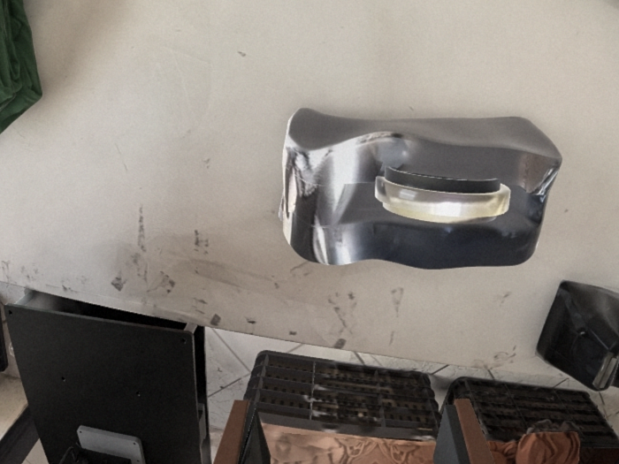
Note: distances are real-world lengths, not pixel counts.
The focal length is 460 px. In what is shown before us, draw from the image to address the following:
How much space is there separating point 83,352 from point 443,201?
90.7 cm

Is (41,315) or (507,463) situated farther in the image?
(507,463)

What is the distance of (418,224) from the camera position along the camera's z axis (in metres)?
0.29

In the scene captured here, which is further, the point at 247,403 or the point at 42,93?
the point at 42,93

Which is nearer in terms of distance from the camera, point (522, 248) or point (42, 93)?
point (522, 248)

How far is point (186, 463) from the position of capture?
98.3 cm

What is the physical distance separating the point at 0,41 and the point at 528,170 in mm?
396

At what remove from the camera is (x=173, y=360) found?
34.99 inches

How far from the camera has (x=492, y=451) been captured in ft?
3.30

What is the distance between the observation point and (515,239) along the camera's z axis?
0.904ft

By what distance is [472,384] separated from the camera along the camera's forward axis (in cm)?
130.0

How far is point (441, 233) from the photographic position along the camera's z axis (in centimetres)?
28.0

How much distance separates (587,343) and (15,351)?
111.5 cm

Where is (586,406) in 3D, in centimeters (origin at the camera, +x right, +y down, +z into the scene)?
(90.4, 56.0, 123.8)

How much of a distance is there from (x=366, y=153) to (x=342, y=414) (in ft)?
3.06

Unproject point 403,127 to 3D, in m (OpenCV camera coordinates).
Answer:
(0.061, -0.069, 0.294)

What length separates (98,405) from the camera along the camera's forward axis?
0.94m
